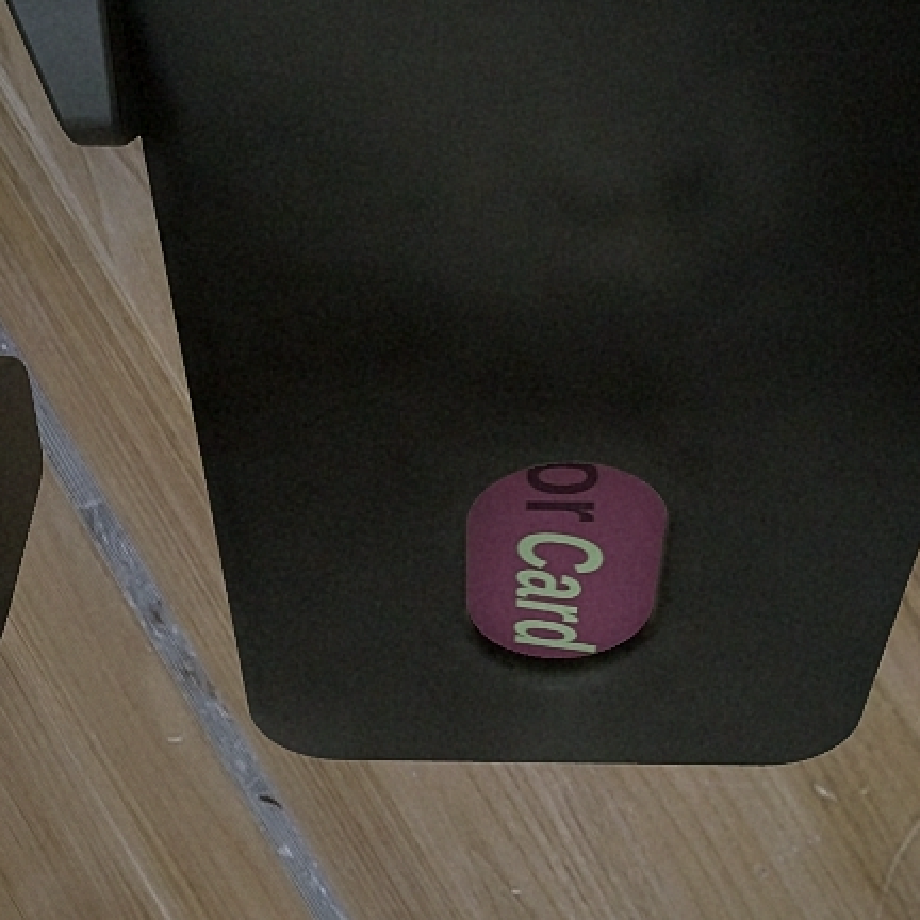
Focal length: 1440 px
**Question:** Teleop check — nudging the hand 21 millimetres forward, would it still be short of the surface at column 444, row 469? Yes or no?
**Answer:** no

**Question:** The surface at column 444, row 469 — how much sideways and how much up or down to line up? Give it in mm.
**Answer:** 12 millimetres left and 10 millimetres down

**Question:** What advance is still needed to bring the fingertips level with the surface at column 576, row 399? Give it in mm.
**Answer:** 7 millimetres

